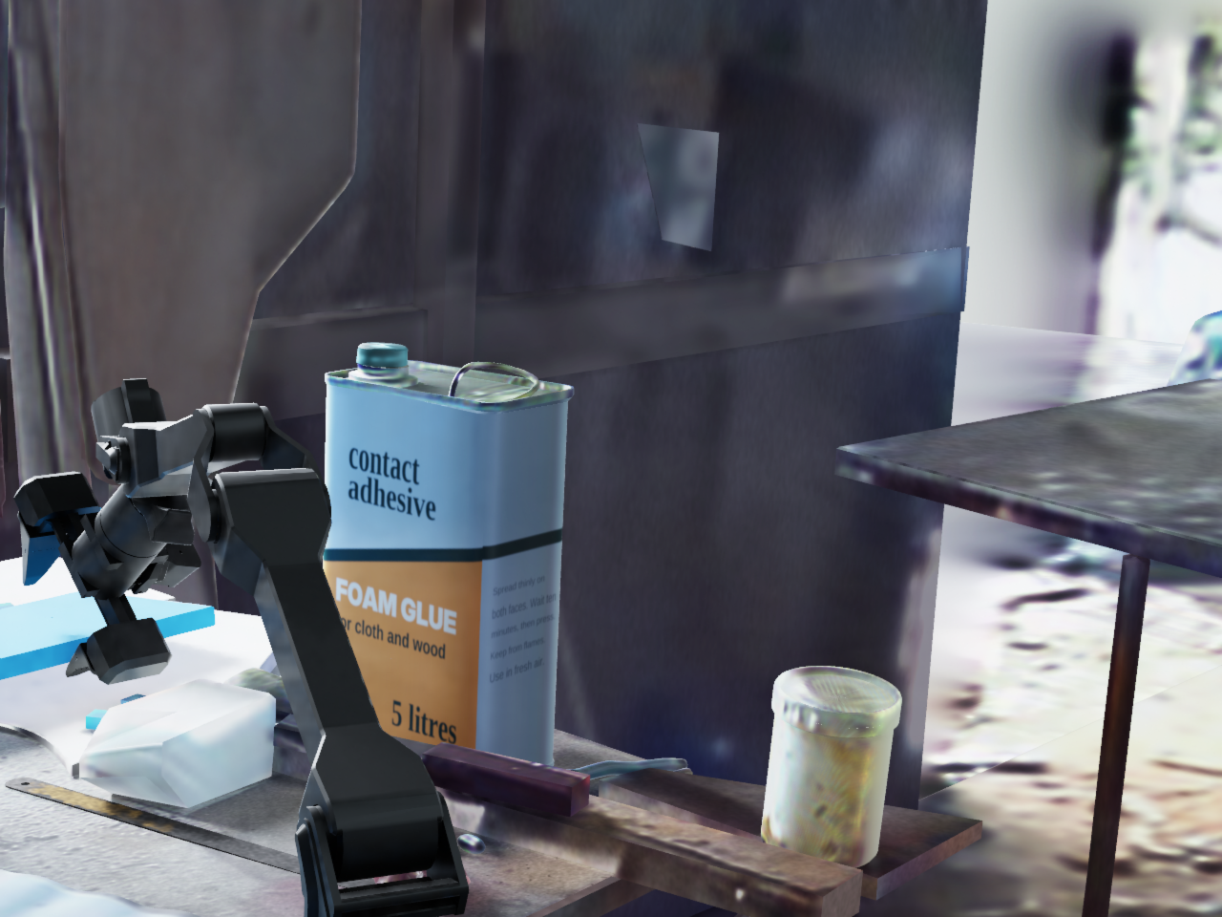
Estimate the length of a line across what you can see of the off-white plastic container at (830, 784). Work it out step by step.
True size ≈ 8.3 cm
Edges: (767, 775), (885, 792)
Apparent size = √((885 - 767)² + (792 - 775)²) = 119 px
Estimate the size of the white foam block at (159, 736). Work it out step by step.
True size ≈ 13.6 cm
Edges: (98, 724), (272, 758)
Apparent size = √((272 - 98)² + (758 - 724)²) = 177 px
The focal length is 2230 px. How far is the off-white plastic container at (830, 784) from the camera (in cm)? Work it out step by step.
Distance from the camera = focal length · true size / apparent size = 2230 · 8.3 / 119 = 155.5 cm
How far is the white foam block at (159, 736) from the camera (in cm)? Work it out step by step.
Distance from the camera = focal length · true size / apparent size = 2230 · 13.6 / 177 = 171.3 cm
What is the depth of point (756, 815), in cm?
162.9
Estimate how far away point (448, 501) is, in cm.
166.5
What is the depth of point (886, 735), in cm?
154.0
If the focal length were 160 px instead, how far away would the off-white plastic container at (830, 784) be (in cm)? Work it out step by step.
Distance from the camera = focal length · true size / apparent size = 160 · 8.3 / 119 = 11.2 cm
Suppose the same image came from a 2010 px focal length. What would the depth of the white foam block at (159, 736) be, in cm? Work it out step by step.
Distance from the camera = focal length · true size / apparent size = 2010 · 13.6 / 177 = 154.4 cm
